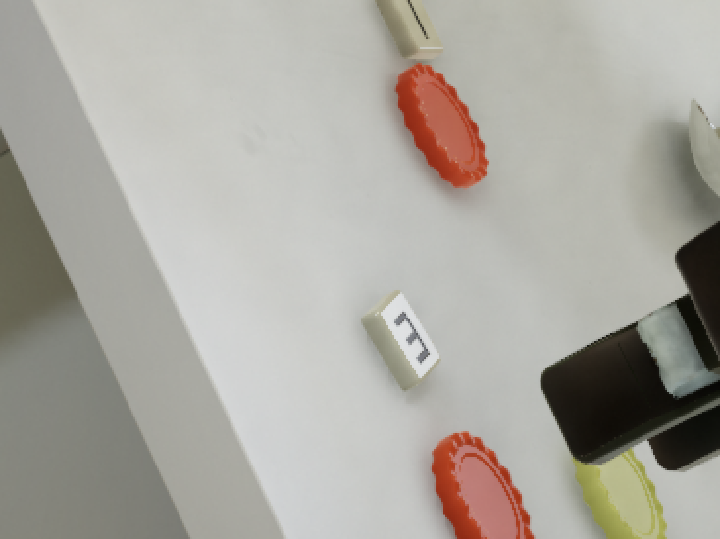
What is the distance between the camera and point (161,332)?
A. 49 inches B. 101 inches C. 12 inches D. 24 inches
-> D
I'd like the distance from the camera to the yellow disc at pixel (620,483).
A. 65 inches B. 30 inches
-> B
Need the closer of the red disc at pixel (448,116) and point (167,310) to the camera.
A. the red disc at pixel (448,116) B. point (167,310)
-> B
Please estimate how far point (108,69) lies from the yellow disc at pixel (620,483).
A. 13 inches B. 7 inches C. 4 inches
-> B
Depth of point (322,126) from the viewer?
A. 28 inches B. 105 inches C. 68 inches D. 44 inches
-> A
